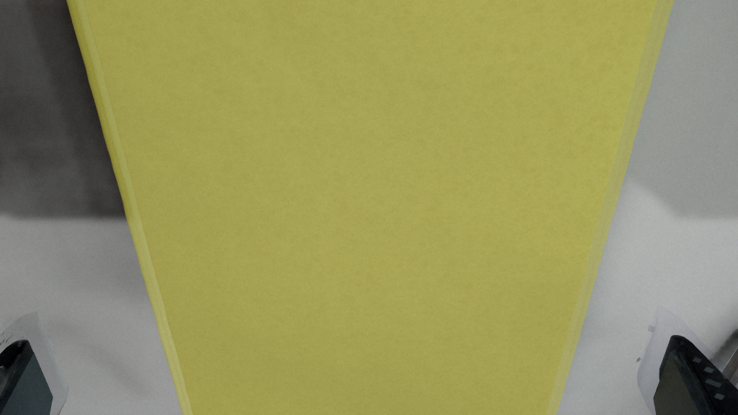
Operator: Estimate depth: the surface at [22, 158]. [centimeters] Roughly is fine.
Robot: 15cm
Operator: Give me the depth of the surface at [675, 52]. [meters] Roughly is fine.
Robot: 0.13m
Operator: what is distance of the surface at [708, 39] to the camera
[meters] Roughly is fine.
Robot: 0.13m
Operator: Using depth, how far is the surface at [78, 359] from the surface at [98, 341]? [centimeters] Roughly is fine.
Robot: 1cm
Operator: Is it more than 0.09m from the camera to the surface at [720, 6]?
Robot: Yes
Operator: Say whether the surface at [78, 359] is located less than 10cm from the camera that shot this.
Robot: No
